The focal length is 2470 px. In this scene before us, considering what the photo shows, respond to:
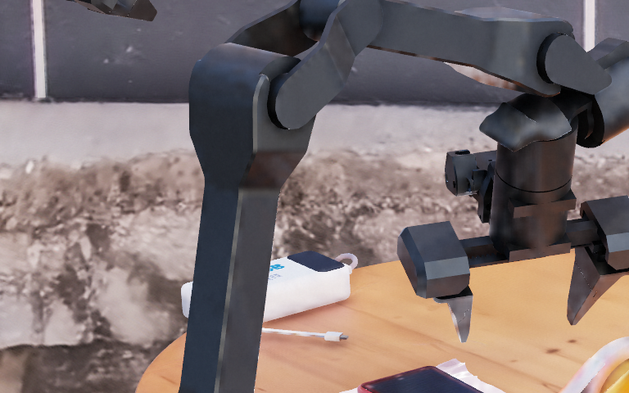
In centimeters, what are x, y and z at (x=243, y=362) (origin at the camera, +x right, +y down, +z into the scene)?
(-4.6, 10.9, 161.6)

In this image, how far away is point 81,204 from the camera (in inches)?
105.32

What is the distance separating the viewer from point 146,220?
8.742ft

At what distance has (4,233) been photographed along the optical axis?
2692mm

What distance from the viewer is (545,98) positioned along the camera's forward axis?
1776mm

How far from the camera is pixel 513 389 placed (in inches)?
80.96

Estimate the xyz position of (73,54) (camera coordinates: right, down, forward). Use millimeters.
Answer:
(-267, -158, 2734)

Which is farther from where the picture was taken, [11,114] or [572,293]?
[11,114]

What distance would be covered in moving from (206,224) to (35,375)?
1.146 metres

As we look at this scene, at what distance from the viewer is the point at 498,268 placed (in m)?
2.348

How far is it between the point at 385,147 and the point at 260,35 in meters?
1.002

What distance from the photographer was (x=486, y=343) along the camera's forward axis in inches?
85.09

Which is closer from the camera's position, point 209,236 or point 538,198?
point 209,236

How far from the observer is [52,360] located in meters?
2.710

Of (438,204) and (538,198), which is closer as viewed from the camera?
(538,198)

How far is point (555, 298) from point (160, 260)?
0.562 m

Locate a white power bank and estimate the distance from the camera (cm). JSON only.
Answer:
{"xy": [309, 291], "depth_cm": 225.4}

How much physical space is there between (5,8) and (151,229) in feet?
1.001
